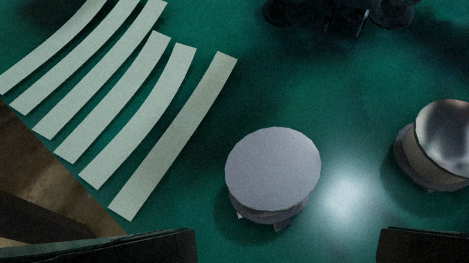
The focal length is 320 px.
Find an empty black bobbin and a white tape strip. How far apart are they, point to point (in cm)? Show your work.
Empty black bobbin: pixel (336, 4), depth: about 16.4 cm
White tape strip: pixel (145, 121), depth: about 15.2 cm
Difference across the image: about 11.2 cm
Depth difference = 16.4 - 15.2 = 1.2 cm
Distance = sqrt(difference across the image^2 + depth difference^2) = sqrt(11.2^2 + 1.2^2) = 11.3 cm
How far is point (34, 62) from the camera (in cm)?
17.1
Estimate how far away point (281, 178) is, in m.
0.113
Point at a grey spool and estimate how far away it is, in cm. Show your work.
Position in the image: (280, 171)
Edge pixels: (255, 222), (286, 127)
Size in pixels = sqrt((286 - 255)^2 + (222 - 127)^2) = 100 px
True size: about 3.9 cm
Depth = focal length * true size / size in pixels = 320 * 3.9 / 100 = 12.5 cm
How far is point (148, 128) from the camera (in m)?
0.150
